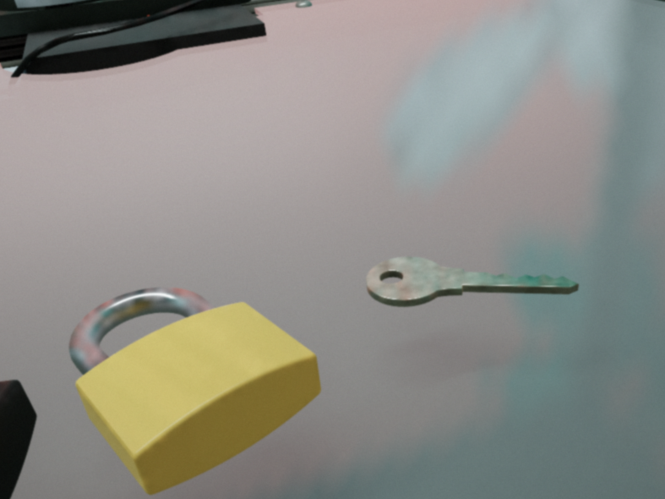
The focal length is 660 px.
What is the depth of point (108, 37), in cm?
32.0
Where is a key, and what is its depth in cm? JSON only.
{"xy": [417, 275], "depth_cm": 13.3}
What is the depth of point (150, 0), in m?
0.350
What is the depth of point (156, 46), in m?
0.311
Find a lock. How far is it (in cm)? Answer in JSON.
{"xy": [234, 353], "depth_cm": 10.0}
